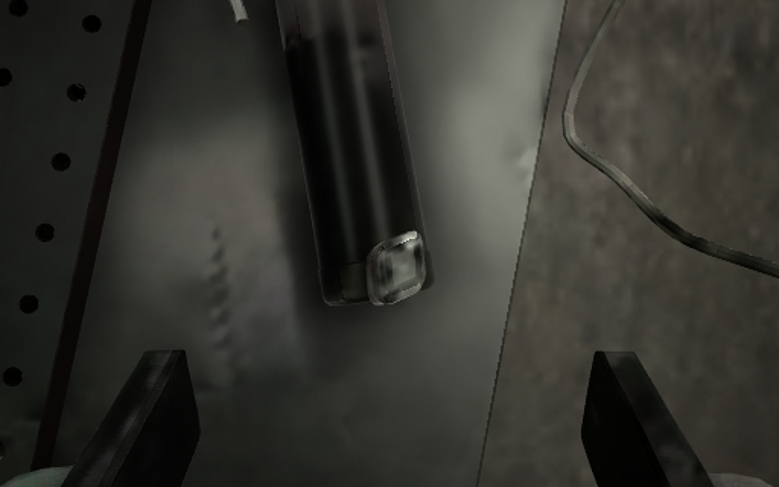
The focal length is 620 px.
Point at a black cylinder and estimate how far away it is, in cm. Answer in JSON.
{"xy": [372, 267], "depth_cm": 19.1}
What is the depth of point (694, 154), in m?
1.099
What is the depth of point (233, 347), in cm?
23.5
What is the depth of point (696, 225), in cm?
109.1
